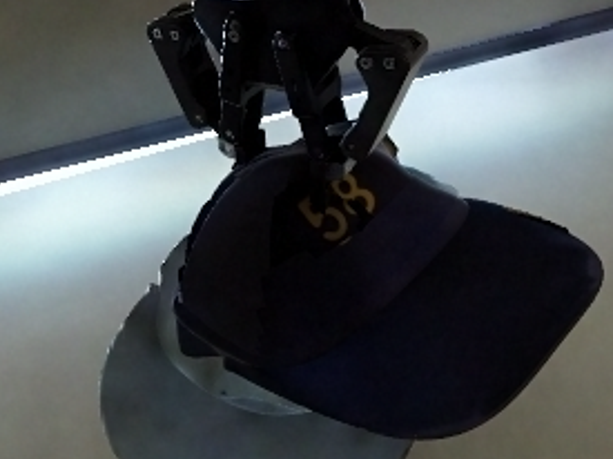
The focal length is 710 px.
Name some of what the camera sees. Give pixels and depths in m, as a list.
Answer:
- dark blue cap [388, 306]: 0.369 m

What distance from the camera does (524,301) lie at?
35.4cm

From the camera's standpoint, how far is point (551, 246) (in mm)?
385

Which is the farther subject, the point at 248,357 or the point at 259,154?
the point at 259,154

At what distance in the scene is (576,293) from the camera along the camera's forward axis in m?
0.355

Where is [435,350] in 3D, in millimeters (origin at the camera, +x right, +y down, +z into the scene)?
(60, 57, 342)

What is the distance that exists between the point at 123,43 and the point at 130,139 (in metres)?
0.084

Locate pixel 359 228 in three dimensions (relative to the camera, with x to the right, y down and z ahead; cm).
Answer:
(2.9, -0.1, 39.3)

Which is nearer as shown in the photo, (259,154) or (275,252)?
(275,252)

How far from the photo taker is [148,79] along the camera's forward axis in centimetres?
55.7

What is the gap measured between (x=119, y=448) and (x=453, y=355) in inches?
6.38

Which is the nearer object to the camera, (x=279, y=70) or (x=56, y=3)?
(x=279, y=70)

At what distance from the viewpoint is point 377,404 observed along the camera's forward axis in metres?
0.331

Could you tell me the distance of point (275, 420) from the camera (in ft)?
1.243

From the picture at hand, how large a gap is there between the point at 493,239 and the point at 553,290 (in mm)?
47

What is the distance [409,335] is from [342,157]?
0.092 meters

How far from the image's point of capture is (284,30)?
1.028ft

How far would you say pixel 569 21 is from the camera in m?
0.670
